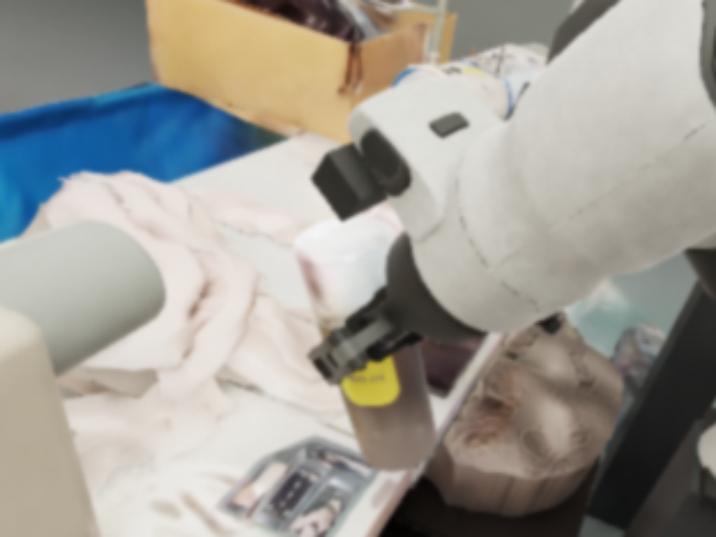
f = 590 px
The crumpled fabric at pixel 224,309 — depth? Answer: 627 mm.
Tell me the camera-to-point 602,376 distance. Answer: 926 mm.
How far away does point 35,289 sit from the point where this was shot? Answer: 396 mm.
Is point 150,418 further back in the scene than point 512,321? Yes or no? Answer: Yes.
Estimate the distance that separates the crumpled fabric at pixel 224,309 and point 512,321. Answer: 400 mm.
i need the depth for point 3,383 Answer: 338 mm.
